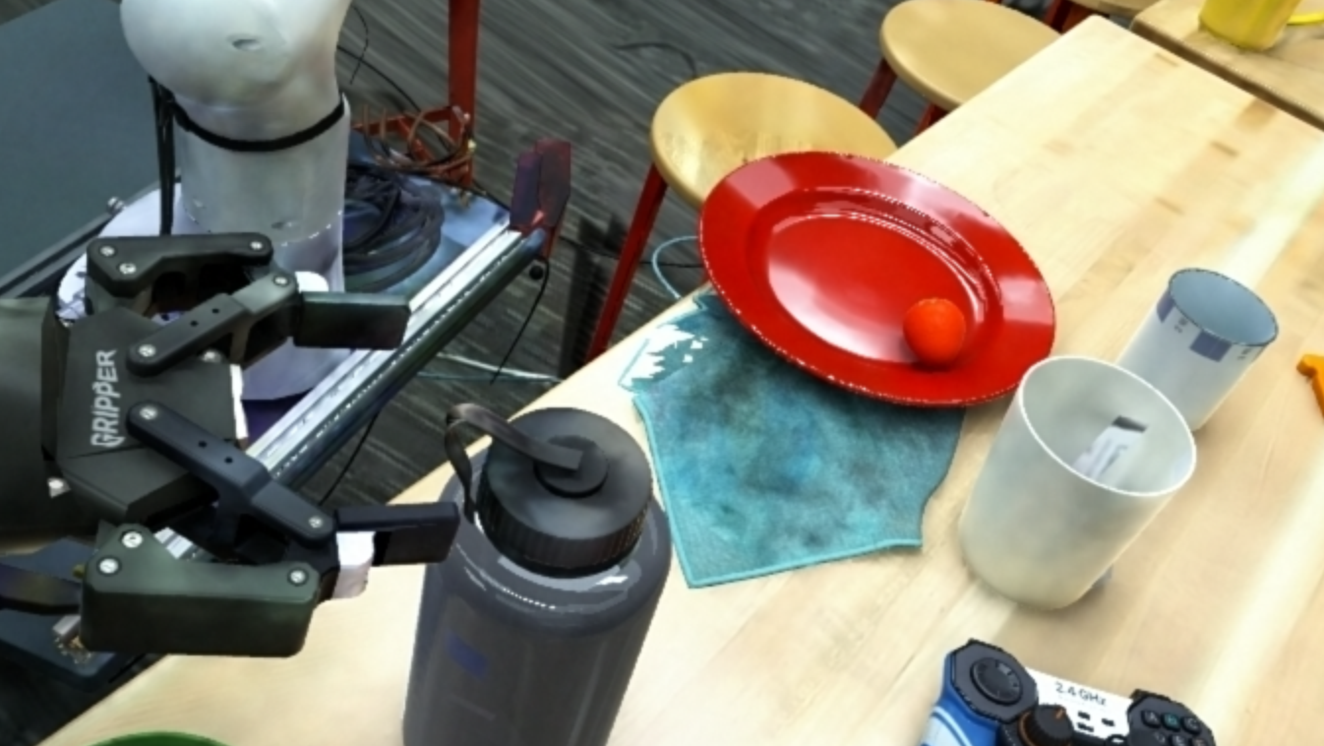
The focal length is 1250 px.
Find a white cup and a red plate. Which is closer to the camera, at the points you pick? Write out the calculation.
White cup: at (1069, 475), depth ≈ 63.5 cm
Red plate: at (864, 233), depth ≈ 93.0 cm
Compare the depths: 63.5 < 93.0
Closer to the camera: white cup
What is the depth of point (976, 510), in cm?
70.8
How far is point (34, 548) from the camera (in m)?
0.348
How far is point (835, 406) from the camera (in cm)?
79.3
